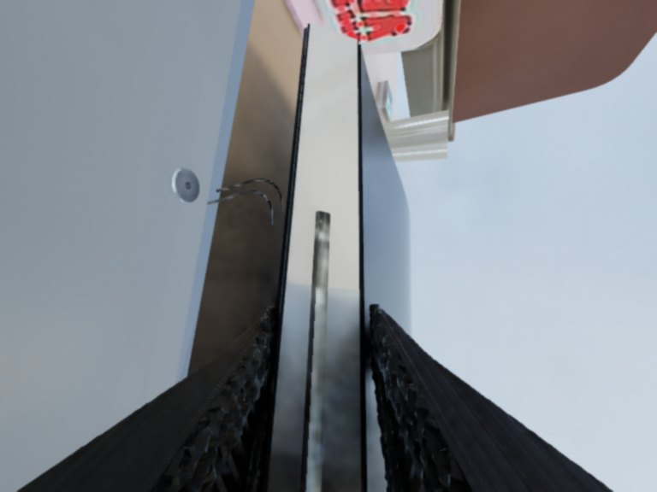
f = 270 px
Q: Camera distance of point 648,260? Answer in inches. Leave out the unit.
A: 49.0
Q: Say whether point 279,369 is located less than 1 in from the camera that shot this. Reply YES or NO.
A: NO
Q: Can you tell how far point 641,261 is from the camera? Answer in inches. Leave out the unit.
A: 49.4
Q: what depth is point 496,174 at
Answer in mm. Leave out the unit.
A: 1570
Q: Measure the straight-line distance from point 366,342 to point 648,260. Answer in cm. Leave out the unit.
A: 188.6
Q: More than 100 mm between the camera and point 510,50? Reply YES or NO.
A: YES
